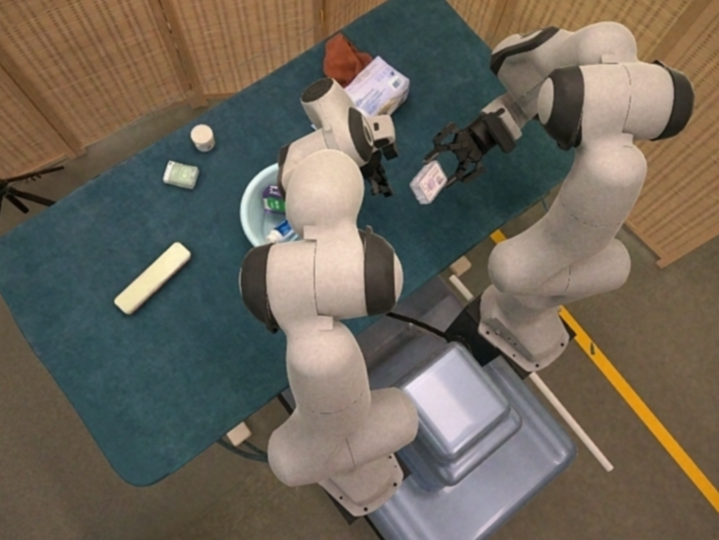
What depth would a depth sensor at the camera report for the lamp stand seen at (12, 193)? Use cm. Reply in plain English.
The picture puts the lamp stand seen at (12, 193) at a depth of 205 cm.
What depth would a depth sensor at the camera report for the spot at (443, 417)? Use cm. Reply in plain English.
The picture puts the spot at (443, 417) at a depth of 135 cm.
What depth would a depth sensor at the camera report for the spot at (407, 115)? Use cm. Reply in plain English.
The picture puts the spot at (407, 115) at a depth of 160 cm.
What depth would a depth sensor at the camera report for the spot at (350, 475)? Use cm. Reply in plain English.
The picture puts the spot at (350, 475) at a depth of 122 cm.
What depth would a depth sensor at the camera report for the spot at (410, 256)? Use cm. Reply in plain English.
The picture puts the spot at (410, 256) at a depth of 148 cm.
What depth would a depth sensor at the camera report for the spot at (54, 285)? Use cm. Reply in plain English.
The picture puts the spot at (54, 285) at a depth of 142 cm.
